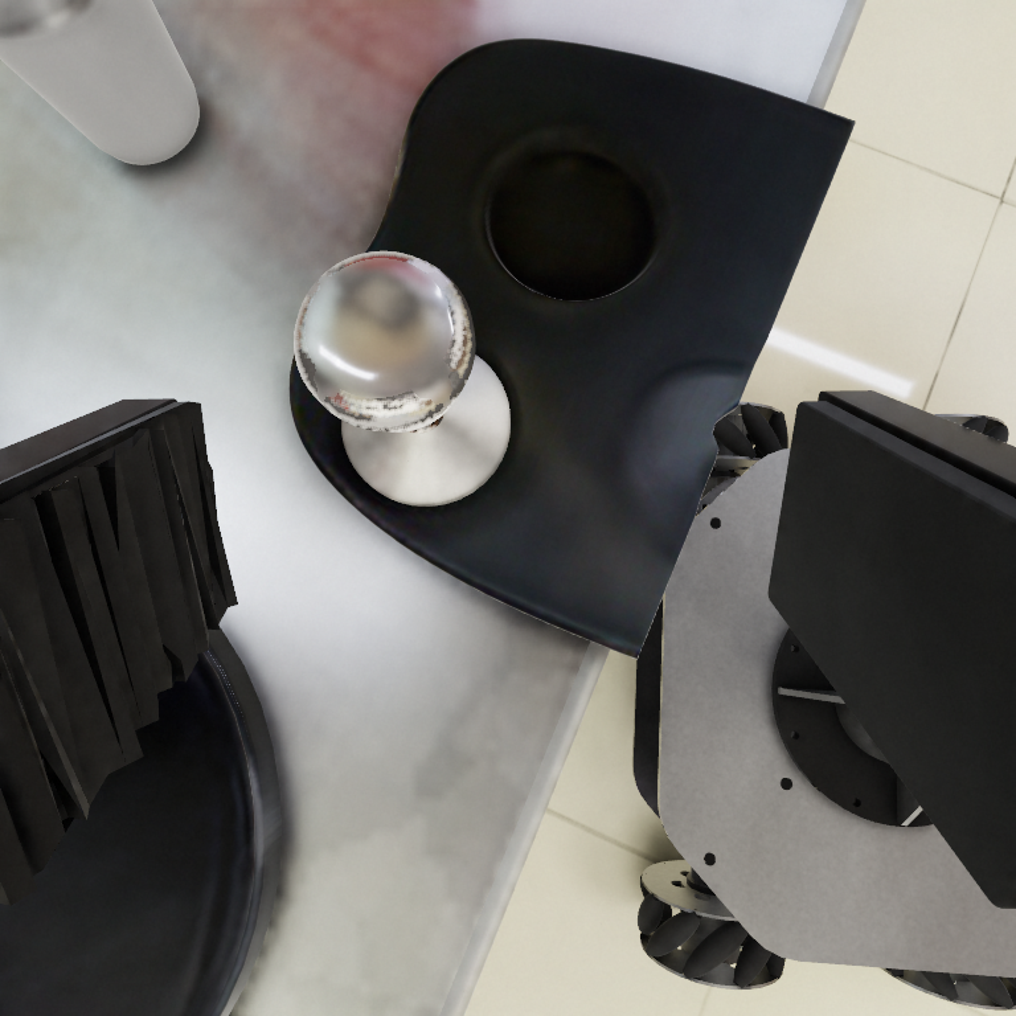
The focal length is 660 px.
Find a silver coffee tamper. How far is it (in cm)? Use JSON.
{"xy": [381, 355], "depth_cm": 14.8}
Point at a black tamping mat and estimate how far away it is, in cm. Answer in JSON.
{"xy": [627, 249], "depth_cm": 24.1}
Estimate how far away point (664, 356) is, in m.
0.232
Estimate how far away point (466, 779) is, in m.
0.220
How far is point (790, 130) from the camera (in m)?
0.241
